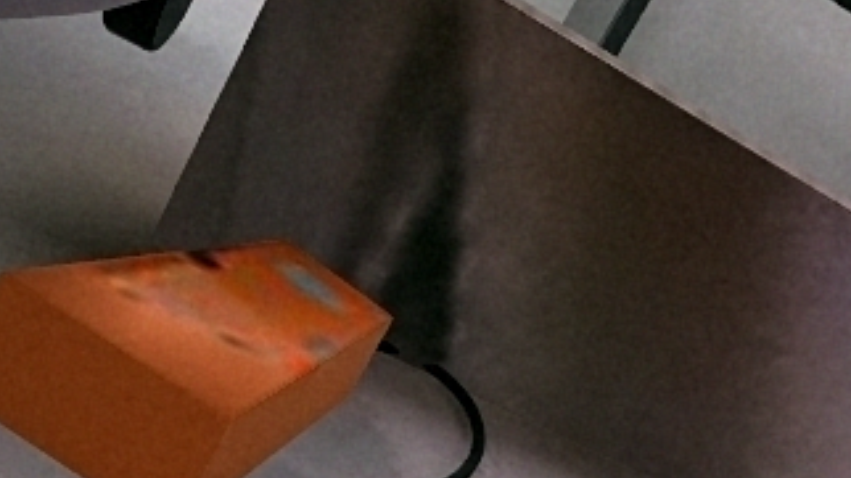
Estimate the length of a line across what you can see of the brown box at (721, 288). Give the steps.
Physical span ≈ 22.1 cm
Edges: (631, 469), (786, 161)
Span in pixels = √((786 - 631)² + (469 - 161)²) = 345 px
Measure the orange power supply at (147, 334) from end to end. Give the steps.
Physical span ≈ 12.6 cm
Edges: (45, 266), (298, 434)
Span in pixels = √((298 - 45)² + (434 - 266)²) = 304 px
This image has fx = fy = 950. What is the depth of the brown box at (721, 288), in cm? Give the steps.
Depth = focal length · physical span / span in pixels = 950 · 22.1 / 345 = 60.9 cm
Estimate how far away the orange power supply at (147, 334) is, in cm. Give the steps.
Depth = focal length · physical span / span in pixels = 950 · 12.6 / 304 = 39.4 cm
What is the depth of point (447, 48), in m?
0.515
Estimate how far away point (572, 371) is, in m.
0.593
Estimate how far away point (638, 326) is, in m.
0.588
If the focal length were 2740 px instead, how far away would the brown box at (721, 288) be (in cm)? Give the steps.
Depth = focal length · physical span / span in pixels = 2740 · 22.1 / 345 = 175.5 cm
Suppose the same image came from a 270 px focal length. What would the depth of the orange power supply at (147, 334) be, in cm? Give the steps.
Depth = focal length · physical span / span in pixels = 270 · 12.6 / 304 = 11.2 cm
